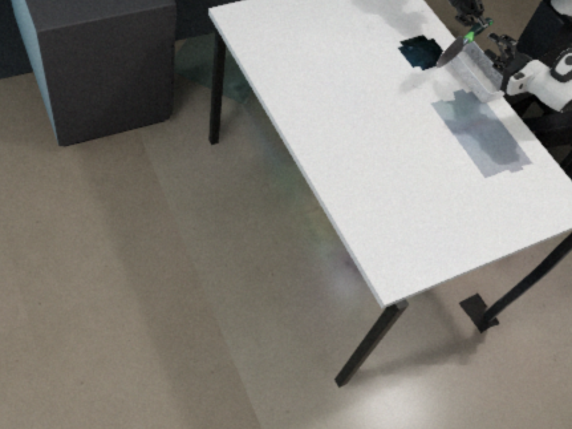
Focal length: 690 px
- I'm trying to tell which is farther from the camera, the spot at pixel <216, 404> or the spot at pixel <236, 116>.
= spot at pixel <236, 116>
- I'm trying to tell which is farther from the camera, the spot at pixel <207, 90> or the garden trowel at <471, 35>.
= spot at pixel <207, 90>
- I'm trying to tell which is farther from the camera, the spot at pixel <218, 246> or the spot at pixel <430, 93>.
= spot at pixel <218, 246>
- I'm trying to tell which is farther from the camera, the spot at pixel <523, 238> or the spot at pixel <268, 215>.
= spot at pixel <268, 215>
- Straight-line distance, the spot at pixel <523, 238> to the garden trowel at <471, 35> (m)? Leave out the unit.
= 0.68
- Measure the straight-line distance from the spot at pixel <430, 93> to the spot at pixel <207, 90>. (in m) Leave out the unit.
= 1.21
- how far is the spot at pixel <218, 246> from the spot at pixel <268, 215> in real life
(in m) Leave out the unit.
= 0.26
